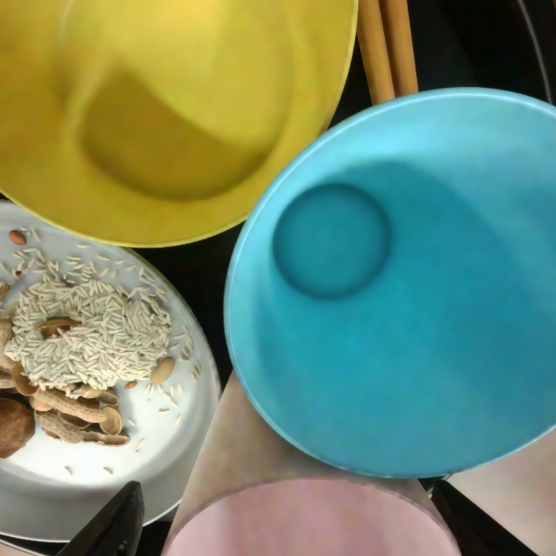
Looking through the camera, the spot at (482, 546) is about 2.9 inches away.
The spot at (81, 368) is at a depth of 5.1 inches.
The distance between the lens and the spot at (489, 27) is 4.0 inches.
Relative to the camera, the spot at (349, 508) sits at a depth of 4.6 inches.
